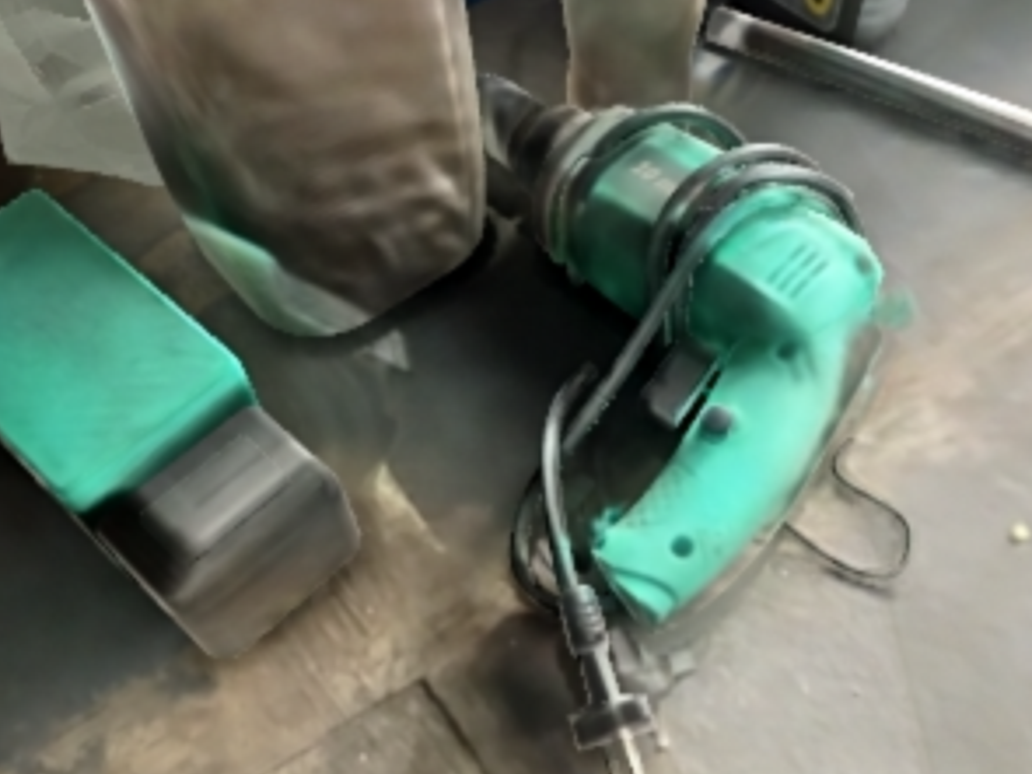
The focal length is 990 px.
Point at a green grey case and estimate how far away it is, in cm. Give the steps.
Pixel: (145, 474)
Endpoints: (45, 486), (208, 332)
Span in the image = sqrt((208 - 45)**2 + (486 - 332)**2) = 224 px
True span ~ 7.8 cm
Distance from the camera = focal length * true span / span in the image = 990 * 7.8 / 224 = 34.5 cm
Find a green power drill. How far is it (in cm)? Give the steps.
Pixel: (806, 341)
Endpoints: (626, 608), (835, 221)
Span in the image = sqrt((835 - 626)**2 + (608 - 221)**2) = 440 px
True span ~ 17.1 cm
Distance from the camera = focal length * true span / span in the image = 990 * 17.1 / 440 = 38.5 cm
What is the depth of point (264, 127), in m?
0.340
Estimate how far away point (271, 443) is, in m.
0.361
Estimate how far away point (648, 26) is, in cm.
40.1
